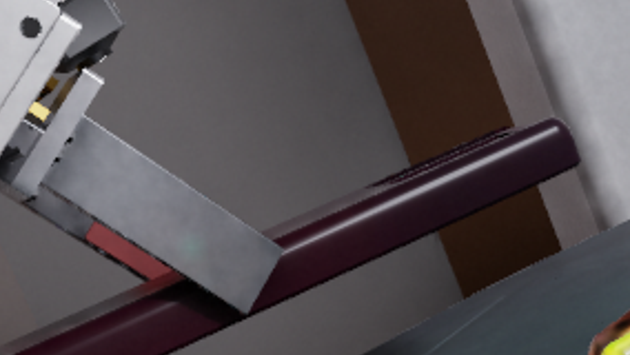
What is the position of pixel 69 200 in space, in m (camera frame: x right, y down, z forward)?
(-0.068, 0.006, 0.372)

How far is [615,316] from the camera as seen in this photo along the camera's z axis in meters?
0.467

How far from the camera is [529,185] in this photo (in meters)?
0.436

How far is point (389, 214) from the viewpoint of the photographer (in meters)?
0.418

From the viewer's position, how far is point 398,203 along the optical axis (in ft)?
1.376

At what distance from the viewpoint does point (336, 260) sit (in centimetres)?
41.0

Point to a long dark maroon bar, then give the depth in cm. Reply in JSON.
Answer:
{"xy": [138, 320], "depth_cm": 38.7}

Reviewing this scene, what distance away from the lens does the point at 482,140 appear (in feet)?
1.549

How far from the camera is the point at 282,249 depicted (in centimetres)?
39.7

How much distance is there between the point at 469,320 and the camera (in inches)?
20.90
